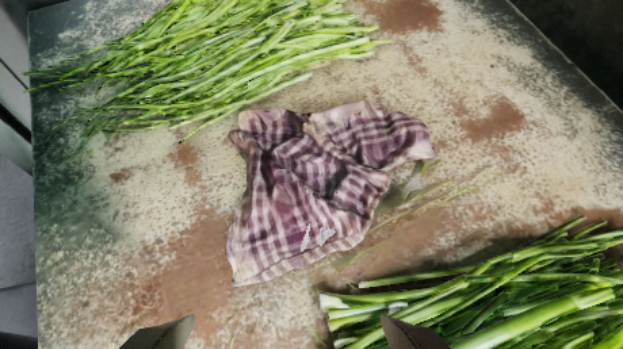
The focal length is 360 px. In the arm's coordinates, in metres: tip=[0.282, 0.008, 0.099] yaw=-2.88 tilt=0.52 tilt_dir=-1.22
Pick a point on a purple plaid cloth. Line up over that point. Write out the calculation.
Purple plaid cloth: at (336, 187)
Where the gripper would land: (300, 342)
Gap right in the picture ≈ 0.039 m
Gap up in the picture ≈ 0.148 m
Picture right, in the arm's axes = (cos(yaw), sin(yaw)) = (cos(-2.88), sin(-2.88)) = (-0.966, -0.259)
Picture up, in the arm's axes = (-sin(yaw), cos(yaw)) = (0.259, -0.966)
Move = gap right · picture right + gap up · picture up = 0.039 · (-0.966, -0.259) + 0.148 · (0.259, -0.966) = (0.001, -0.153) m
Goal = tip + move = (0.282, 0.008) + (0.001, -0.153) = (0.283, -0.145) m
Distance to move = √(0.001² + (-0.153)²) = 0.153 m
Lined up already (within 0.02 m)? 0.153 ≥ 0.02, so no
